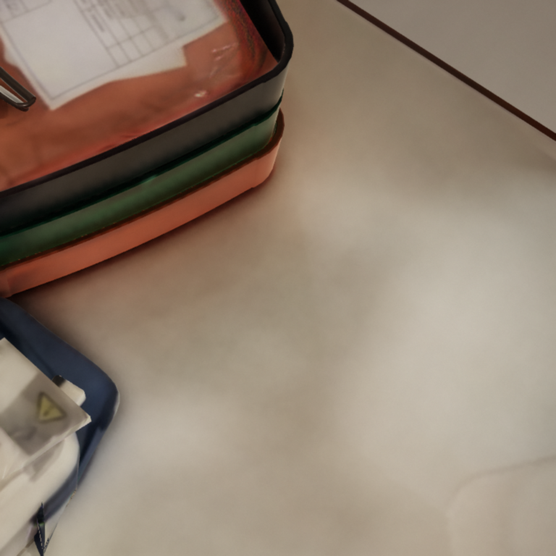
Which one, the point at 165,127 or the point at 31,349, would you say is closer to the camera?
the point at 165,127

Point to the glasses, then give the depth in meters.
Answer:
(32, 98), 0.692 meters

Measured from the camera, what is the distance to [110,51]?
719 millimetres

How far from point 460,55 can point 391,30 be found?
106.9 cm

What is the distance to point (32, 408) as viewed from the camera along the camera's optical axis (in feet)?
2.208

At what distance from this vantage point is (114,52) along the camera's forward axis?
71.8cm

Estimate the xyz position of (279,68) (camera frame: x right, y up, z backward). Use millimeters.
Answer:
(0, 93, -678)

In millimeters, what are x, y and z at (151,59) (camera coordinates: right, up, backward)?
(-59, 103, -717)

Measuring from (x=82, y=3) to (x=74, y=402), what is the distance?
193 millimetres

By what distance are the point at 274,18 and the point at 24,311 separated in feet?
0.615

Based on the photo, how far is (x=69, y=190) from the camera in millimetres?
676

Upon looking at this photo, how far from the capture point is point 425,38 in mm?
1878

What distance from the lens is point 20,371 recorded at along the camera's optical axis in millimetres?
683

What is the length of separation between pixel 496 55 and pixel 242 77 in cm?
121.2

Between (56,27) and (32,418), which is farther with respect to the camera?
(56,27)

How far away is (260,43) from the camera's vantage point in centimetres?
70.4

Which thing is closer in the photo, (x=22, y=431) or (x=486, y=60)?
(x=22, y=431)

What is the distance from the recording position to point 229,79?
0.708 metres
